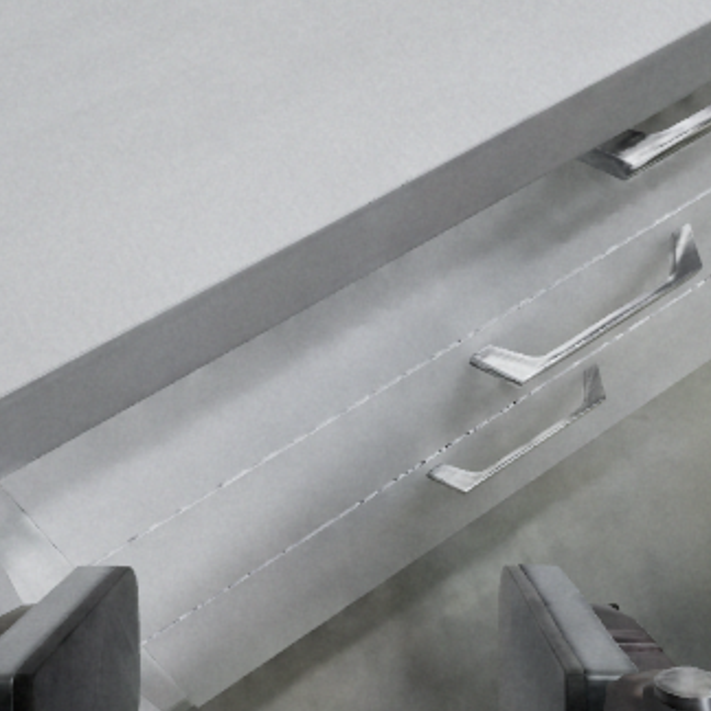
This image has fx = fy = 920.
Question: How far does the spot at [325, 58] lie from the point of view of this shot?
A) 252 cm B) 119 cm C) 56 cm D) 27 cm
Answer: D) 27 cm

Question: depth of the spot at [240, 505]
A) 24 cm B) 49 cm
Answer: B) 49 cm

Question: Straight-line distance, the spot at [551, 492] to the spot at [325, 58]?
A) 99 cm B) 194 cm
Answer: A) 99 cm

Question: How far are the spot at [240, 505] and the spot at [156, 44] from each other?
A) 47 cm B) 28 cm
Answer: B) 28 cm

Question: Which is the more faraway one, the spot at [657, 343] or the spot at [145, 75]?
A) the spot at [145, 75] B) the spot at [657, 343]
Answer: B) the spot at [657, 343]

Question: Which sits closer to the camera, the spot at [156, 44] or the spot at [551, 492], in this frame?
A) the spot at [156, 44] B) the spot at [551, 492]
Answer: A) the spot at [156, 44]

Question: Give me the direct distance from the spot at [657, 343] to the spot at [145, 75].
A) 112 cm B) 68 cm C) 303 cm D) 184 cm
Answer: B) 68 cm

